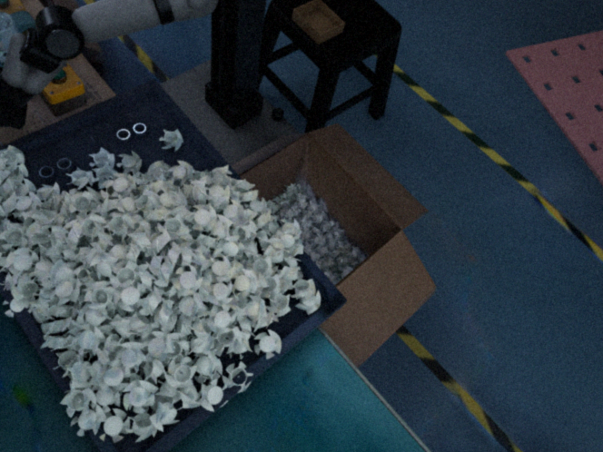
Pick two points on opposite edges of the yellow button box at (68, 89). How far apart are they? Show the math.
Real span ≈ 8.1 cm
Edge pixels: (47, 106), (81, 80)
Span in the image = √((81 − 47)² + (106 − 80)²) = 43 px
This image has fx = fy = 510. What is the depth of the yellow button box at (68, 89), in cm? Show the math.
Distance from the camera = focal length × real span / span in the image = 510 × 8.1 / 43 = 96.1 cm
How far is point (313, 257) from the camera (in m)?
1.554
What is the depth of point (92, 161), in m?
0.919
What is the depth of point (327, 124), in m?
2.012
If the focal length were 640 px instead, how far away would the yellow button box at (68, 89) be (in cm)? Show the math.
Distance from the camera = focal length × real span / span in the image = 640 × 8.1 / 43 = 120.6 cm
